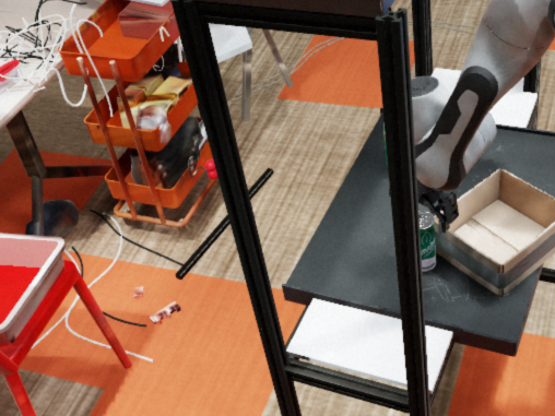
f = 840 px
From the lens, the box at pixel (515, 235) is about 1.78 metres away.
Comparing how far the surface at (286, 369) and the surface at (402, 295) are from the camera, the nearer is the surface at (402, 295).
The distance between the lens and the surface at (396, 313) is 1.68 metres.
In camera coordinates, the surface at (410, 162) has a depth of 1.14 metres.
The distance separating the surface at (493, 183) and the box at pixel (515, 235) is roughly 0.12 metres.
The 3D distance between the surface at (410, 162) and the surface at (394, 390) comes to 0.60 metres.
